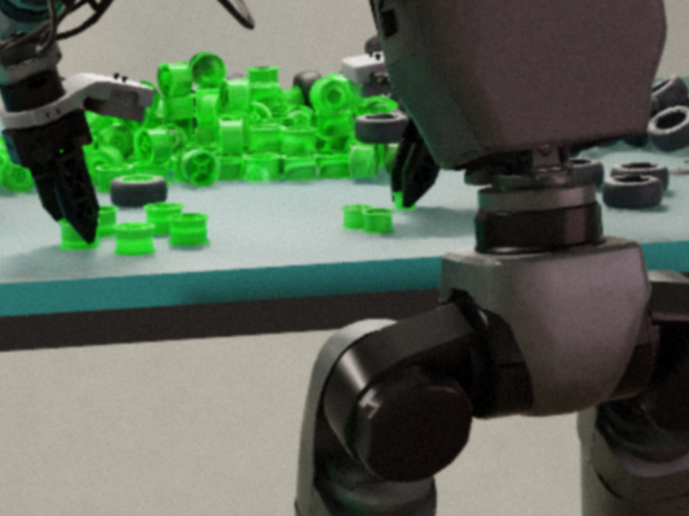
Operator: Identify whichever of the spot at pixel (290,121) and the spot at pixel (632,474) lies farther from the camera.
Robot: the spot at pixel (290,121)
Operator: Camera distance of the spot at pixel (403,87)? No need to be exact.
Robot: 2.0 m
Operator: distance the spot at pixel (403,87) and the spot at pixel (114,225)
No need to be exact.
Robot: 0.3 m
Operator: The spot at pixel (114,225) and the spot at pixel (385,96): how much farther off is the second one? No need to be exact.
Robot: 0.4 m
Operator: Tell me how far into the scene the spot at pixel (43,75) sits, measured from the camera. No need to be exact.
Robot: 2.1 m
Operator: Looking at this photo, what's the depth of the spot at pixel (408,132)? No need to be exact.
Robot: 2.3 m
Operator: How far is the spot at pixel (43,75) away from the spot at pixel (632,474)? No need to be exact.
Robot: 0.5 m
